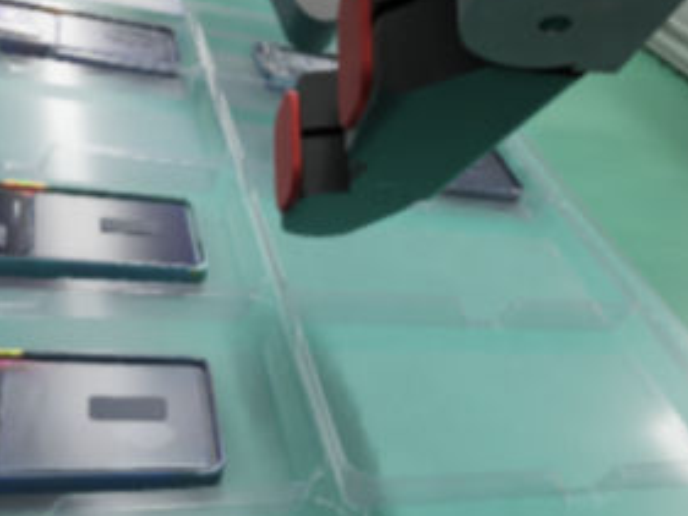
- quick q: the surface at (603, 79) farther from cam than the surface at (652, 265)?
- yes
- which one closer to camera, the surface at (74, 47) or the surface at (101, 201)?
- the surface at (101, 201)
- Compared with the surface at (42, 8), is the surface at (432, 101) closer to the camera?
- yes
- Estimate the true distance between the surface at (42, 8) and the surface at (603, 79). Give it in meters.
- 0.448 m
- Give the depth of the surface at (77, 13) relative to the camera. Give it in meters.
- 0.515 m
